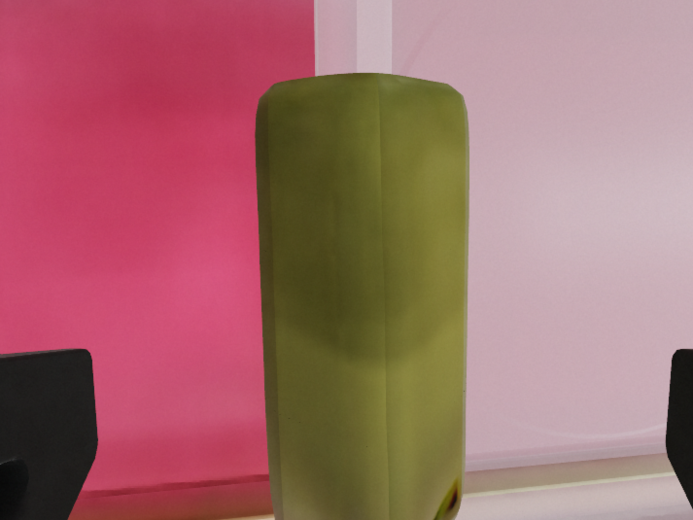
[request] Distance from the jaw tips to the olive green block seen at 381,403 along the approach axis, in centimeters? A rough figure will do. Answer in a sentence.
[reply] The olive green block seen at 381,403 lies ahead of the gripper tips, along the gripper axis, by 3 centimeters.
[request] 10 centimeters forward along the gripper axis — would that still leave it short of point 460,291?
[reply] no
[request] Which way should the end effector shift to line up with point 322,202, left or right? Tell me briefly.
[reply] Relative to the gripper, point 322,202 is on the left.
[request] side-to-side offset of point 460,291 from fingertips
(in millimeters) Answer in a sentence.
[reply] The side offset from the fingertips to point 460,291 works out to 16 millimeters to the right.
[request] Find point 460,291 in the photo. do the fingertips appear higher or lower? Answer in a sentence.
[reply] In the photo, the fingertips appear lower than point 460,291.
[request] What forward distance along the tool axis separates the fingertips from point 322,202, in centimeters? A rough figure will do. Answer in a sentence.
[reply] Projected onto the approach axis, the distance from the fingertips to point 322,202 comes to 3 centimeters.
